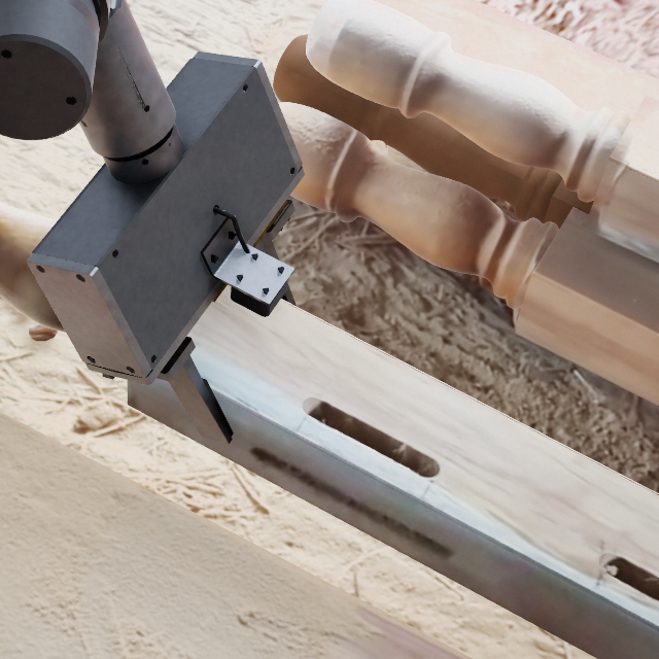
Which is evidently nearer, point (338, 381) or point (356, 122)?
point (338, 381)

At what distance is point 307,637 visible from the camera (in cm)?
106.2

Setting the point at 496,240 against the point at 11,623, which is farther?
the point at 496,240

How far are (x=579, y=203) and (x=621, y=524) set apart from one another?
12.27 inches

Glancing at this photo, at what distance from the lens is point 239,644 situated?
1.055 metres

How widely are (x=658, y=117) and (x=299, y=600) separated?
1.298 ft

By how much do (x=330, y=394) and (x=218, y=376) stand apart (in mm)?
63

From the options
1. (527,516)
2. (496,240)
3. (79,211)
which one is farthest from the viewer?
(496,240)

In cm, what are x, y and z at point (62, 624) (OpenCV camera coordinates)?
(-15.1, 16.6, 105.1)

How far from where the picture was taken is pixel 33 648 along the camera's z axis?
104.2 centimetres

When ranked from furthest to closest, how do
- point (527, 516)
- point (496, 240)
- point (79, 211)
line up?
1. point (496, 240)
2. point (527, 516)
3. point (79, 211)

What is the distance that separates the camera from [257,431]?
104.2 centimetres

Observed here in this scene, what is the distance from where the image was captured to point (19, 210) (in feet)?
3.636

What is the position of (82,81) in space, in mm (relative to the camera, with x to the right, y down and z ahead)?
(-105, -105, 792)

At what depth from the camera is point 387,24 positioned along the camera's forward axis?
1236 millimetres

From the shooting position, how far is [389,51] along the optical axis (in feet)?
4.037

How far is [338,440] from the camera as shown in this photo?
3.361ft

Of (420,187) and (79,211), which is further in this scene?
(420,187)

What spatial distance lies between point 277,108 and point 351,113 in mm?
302

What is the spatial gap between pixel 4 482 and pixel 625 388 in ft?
1.399

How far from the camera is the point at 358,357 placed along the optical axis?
105.4 centimetres

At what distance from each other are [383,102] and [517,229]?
4.87 inches

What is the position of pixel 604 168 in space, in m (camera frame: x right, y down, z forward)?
(0.178, -0.104, 1.204)
